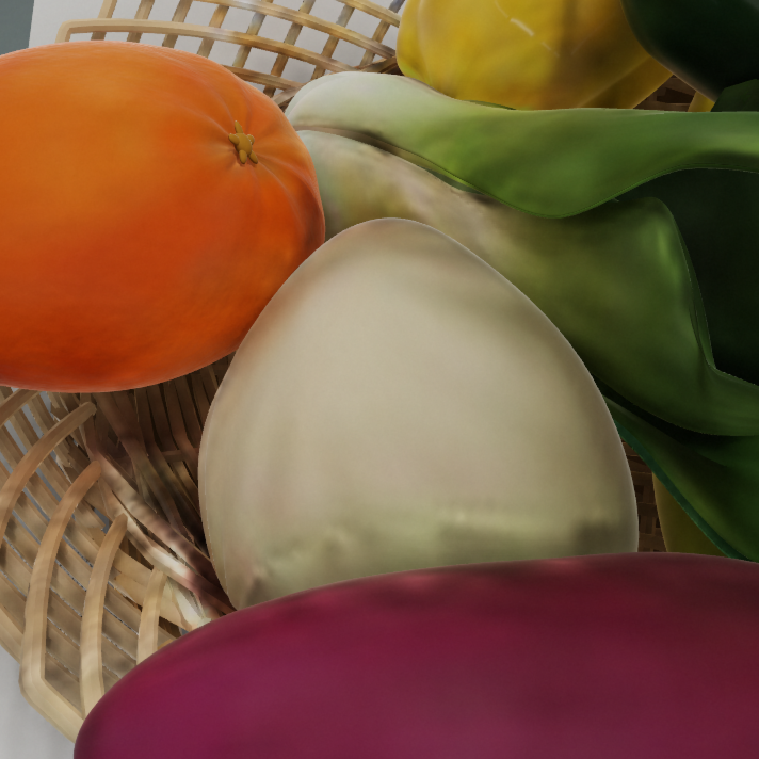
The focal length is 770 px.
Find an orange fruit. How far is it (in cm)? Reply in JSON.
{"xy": [53, 262], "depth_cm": 10.8}
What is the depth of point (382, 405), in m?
0.10
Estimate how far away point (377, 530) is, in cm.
9.6
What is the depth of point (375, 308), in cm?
10.6
